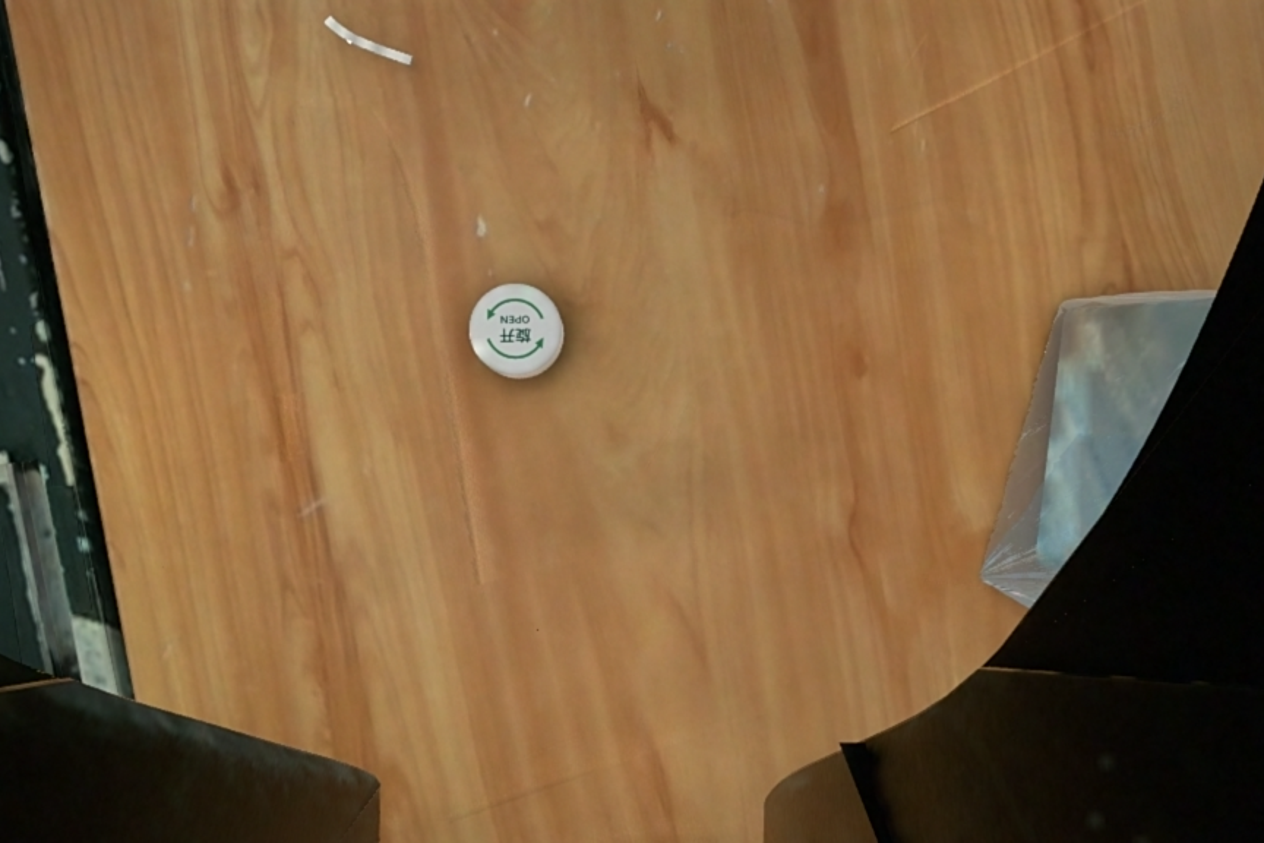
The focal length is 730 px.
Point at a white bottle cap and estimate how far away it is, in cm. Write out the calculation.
Pixel: (509, 325)
Opposite edges: (469, 331), (563, 331)
Size in pixels = 563 - 469 = 94 px
Real size: about 3.0 cm
Depth = focal length * real size / size in pixels = 730 * 3.0 / 94 = 23.3 cm
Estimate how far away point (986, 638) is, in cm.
26.6
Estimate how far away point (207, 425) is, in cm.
24.4
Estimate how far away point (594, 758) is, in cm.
25.5
